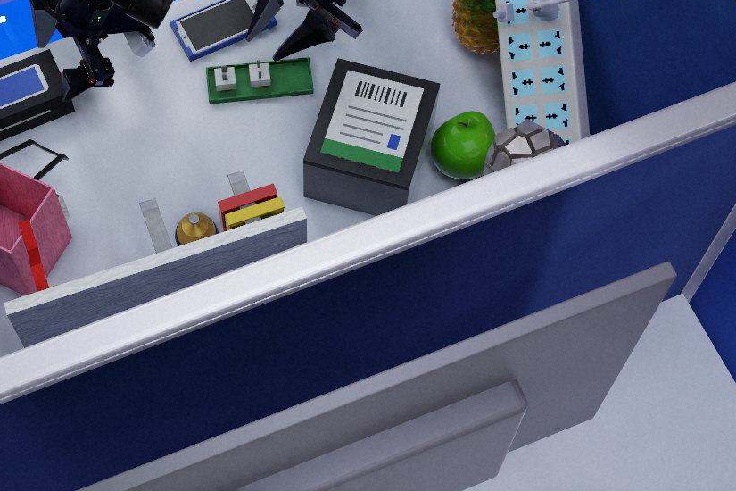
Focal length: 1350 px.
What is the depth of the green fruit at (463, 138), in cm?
163.9
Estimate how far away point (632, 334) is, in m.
1.13
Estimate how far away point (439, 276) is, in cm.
125.2
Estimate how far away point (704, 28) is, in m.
1.35
